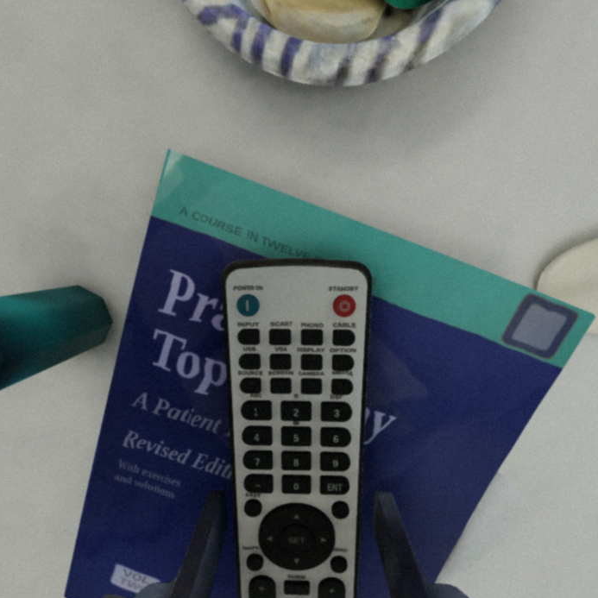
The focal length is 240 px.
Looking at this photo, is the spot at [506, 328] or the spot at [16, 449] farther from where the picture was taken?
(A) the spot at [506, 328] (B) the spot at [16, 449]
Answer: B
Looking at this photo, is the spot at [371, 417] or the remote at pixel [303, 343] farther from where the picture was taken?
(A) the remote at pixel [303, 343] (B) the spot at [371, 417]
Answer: B
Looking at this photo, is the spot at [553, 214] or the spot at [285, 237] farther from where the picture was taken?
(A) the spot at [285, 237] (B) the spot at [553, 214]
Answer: B
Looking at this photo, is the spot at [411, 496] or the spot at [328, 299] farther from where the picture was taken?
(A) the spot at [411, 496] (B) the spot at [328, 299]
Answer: A
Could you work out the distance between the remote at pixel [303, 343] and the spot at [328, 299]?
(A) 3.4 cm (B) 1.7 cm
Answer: B
